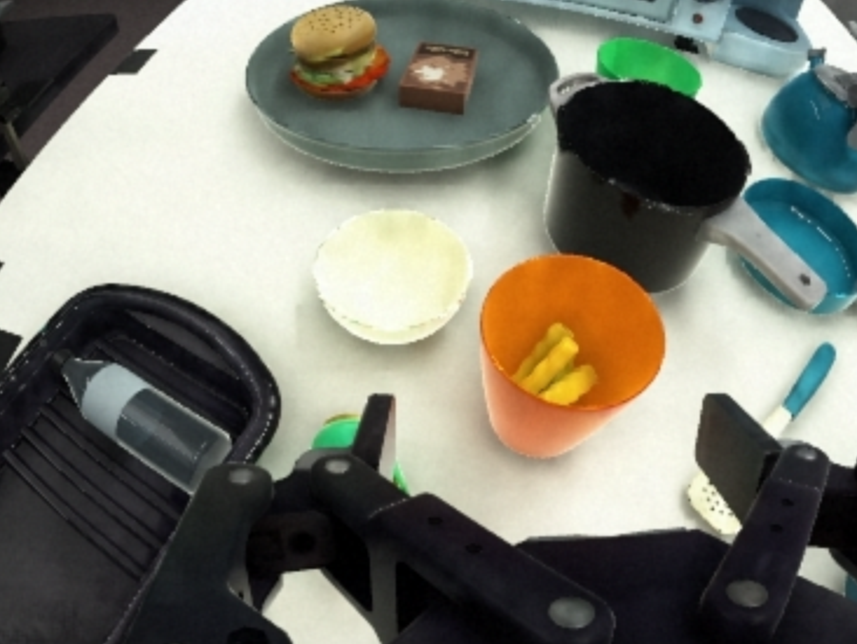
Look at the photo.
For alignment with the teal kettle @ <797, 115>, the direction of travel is right.
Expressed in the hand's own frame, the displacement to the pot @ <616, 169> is 9 cm to the right, 7 cm up and 25 cm forward.
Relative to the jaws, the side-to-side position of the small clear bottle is 16 cm to the left.
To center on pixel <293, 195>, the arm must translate left.
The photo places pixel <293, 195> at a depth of 39 cm.
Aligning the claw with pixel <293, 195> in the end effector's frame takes 13 cm to the left and 5 cm up.
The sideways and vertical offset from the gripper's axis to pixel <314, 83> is 13 cm to the left and 13 cm up.
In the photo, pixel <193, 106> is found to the left of the gripper.
